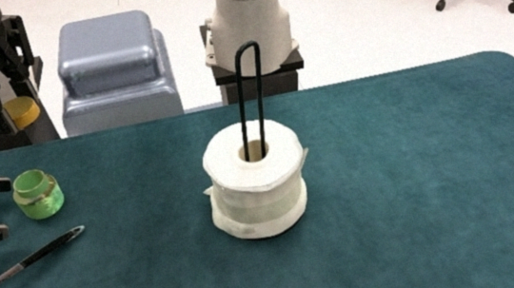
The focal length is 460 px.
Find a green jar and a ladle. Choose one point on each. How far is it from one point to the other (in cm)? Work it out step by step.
Green jar: pixel (48, 194), depth ≈ 63.2 cm
Ladle: pixel (59, 241), depth ≈ 60.5 cm
Difference across the image ≈ 6.8 cm
Depth difference = 63.2 − 60.5 = 2.7 cm
Total distance = √(difference across the image² + depth difference²) = √(6.8² + 2.7²) = 7.3 cm
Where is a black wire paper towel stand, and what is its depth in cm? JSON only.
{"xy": [239, 52], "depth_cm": 44.9}
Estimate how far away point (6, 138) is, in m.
0.80
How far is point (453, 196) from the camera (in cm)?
63.4
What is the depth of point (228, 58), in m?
0.84
